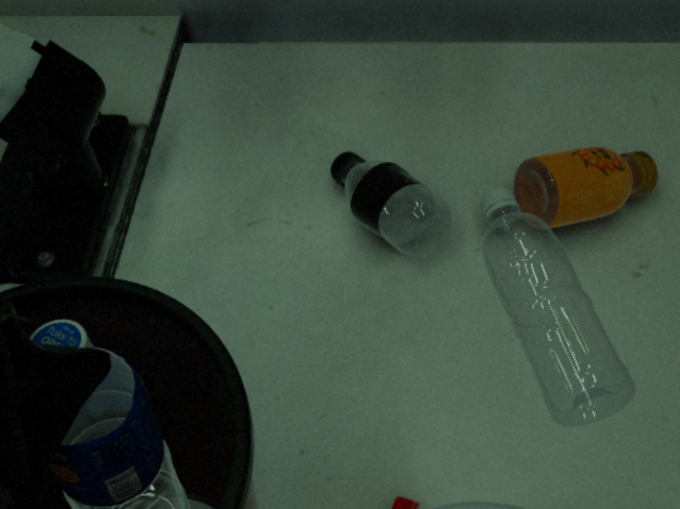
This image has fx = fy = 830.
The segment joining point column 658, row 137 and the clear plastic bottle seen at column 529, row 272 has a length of twenty-seven centimetres.
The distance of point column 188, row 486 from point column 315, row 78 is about forty-seven centimetres.
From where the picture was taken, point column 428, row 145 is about eighty-three centimetres away.
